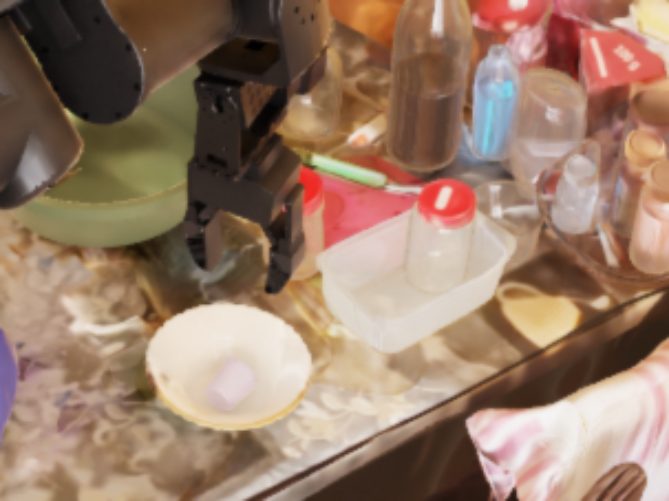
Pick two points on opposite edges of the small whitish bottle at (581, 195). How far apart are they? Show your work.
Physical span ≈ 4.3 cm
Edge pixels: (556, 189), (598, 199)
Span in the image = sqrt((598 - 556)^2 + (199 - 189)^2) = 43 px
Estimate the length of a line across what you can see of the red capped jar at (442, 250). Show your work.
Physical span ≈ 6.3 cm
Edge pixels: (406, 245), (469, 254)
Span in the image = sqrt((469 - 406)^2 + (254 - 245)^2) = 64 px
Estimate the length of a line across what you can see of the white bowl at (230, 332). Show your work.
Physical span ≈ 15.7 cm
Edge pixels: (146, 366), (313, 366)
Span in the image = 313 - 146 = 167 px
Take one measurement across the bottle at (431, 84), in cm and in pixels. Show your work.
Physical span ≈ 7.9 cm
Edge pixels: (391, 81), (467, 88)
Span in the image = sqrt((467 - 391)^2 + (88 - 81)^2) = 76 px
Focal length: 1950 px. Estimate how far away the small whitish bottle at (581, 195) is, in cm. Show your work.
Distance = focal length * physical span / span in the image = 1950 * 4.3 / 43 = 195.0 cm
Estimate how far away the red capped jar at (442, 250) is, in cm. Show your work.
Distance = focal length * physical span / span in the image = 1950 * 6.3 / 64 = 192.0 cm
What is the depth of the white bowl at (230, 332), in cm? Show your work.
Distance = focal length * physical span / span in the image = 1950 * 15.7 / 167 = 183.3 cm
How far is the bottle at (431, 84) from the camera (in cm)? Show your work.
Distance = focal length * physical span / span in the image = 1950 * 7.9 / 76 = 202.7 cm
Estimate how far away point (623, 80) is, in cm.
203.8
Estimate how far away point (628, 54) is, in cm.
205.0
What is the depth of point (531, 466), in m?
1.73
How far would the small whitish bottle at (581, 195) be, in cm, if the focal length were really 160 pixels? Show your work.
Distance = focal length * physical span / span in the image = 160 * 4.3 / 43 = 16.0 cm
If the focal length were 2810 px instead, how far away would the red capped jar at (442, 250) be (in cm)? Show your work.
Distance = focal length * physical span / span in the image = 2810 * 6.3 / 64 = 276.6 cm
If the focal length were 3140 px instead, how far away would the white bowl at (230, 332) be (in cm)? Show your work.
Distance = focal length * physical span / span in the image = 3140 * 15.7 / 167 = 295.2 cm
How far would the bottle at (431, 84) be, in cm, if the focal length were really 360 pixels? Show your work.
Distance = focal length * physical span / span in the image = 360 * 7.9 / 76 = 37.4 cm
